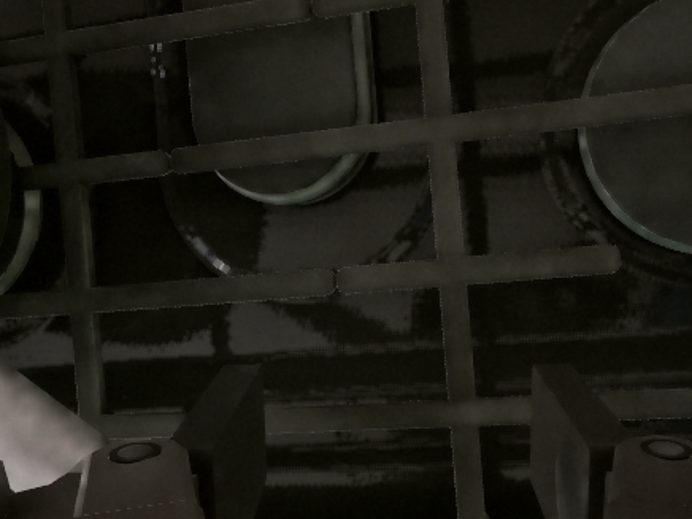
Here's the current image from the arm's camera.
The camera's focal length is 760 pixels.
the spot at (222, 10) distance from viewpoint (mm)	290
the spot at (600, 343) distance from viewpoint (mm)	315
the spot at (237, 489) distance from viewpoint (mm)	109
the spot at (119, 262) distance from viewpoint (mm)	376
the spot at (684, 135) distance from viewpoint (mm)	279
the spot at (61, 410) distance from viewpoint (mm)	197
